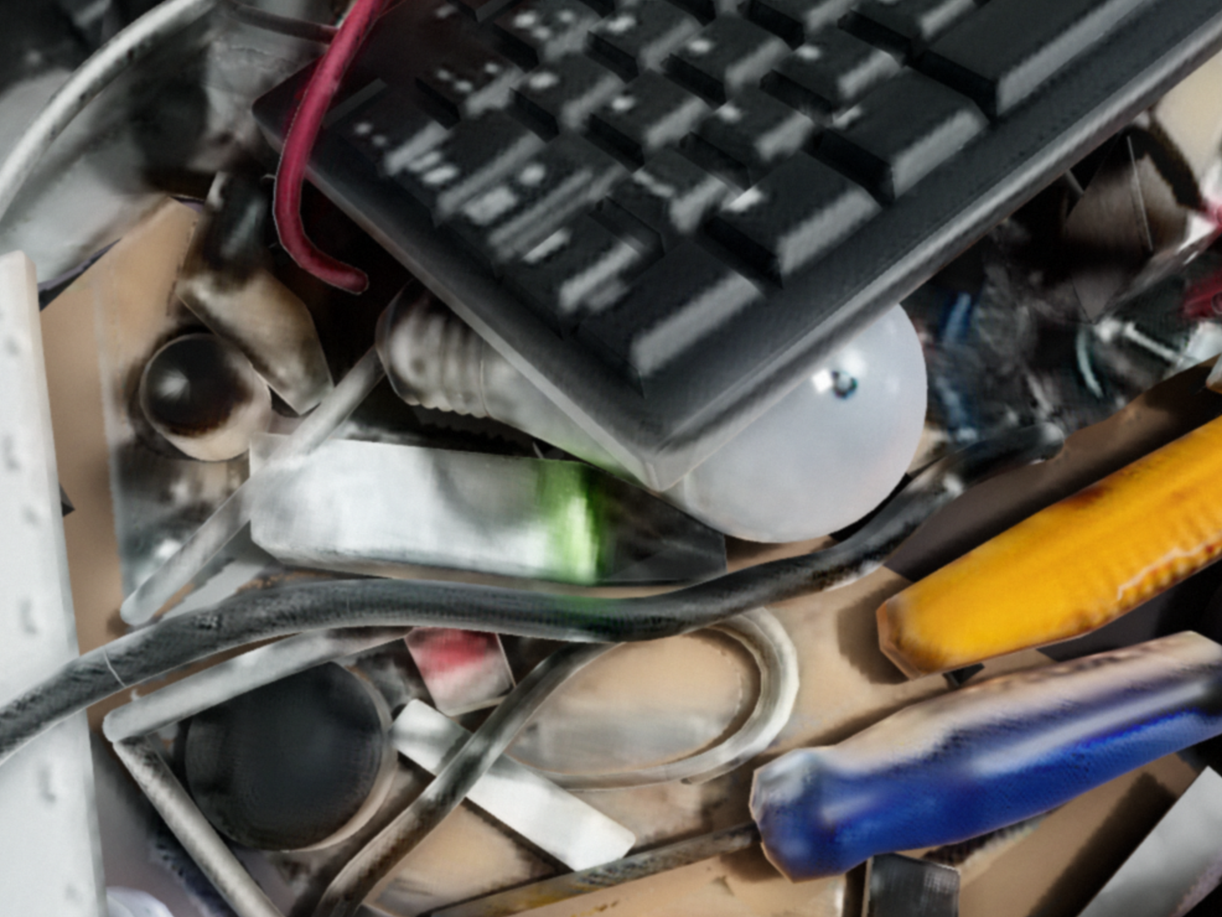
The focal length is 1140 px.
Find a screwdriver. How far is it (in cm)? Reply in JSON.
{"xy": [897, 768], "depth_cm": 20.1}
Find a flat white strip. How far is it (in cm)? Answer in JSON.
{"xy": [591, 833], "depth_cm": 21.5}
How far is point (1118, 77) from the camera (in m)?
0.180
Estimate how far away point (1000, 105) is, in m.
0.180
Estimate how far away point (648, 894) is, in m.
0.220
